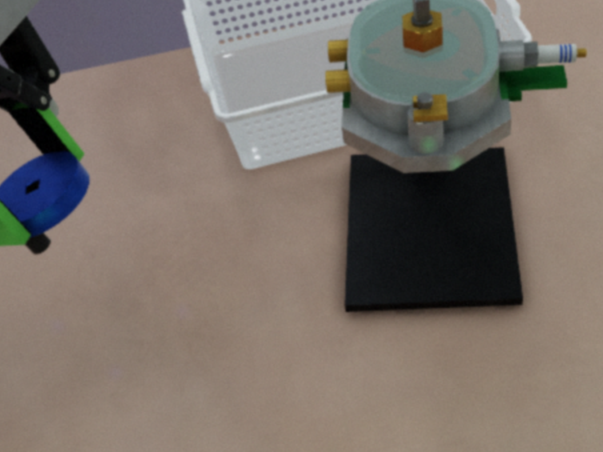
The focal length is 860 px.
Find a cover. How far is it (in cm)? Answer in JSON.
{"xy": [404, 56], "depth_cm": 56.7}
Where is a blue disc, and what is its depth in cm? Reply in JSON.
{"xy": [23, 192], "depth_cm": 53.3}
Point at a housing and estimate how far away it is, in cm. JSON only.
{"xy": [468, 107], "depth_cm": 55.4}
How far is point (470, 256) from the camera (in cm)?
70.5
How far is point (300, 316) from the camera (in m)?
0.693
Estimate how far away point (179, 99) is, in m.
0.882
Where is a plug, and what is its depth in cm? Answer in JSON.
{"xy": [570, 51], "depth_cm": 58.0}
